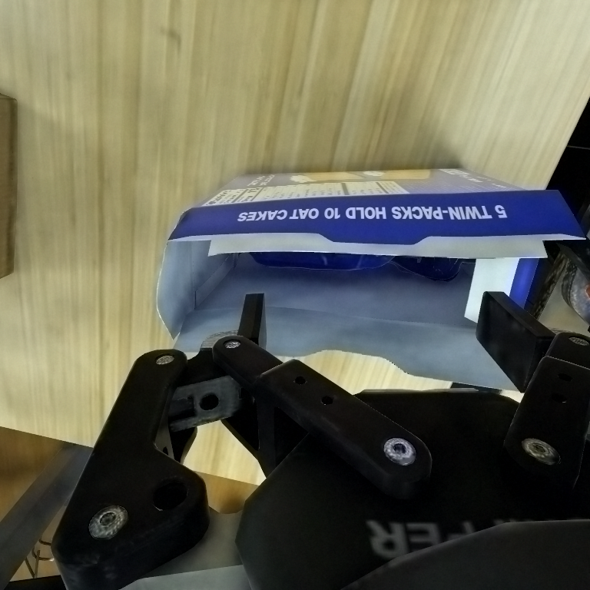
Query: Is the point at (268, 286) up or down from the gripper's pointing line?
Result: Move the gripper down.
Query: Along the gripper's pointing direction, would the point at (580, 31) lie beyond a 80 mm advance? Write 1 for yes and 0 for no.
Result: 1
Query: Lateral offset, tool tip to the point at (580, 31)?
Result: Roughly 159 mm right.
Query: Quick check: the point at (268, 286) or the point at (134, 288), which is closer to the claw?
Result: Closest is the point at (268, 286).
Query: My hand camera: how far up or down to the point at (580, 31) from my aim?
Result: Nudge it 127 mm up.
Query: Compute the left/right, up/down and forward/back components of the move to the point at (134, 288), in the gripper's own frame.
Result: Shift 184 mm left, 73 mm down and 186 mm forward.
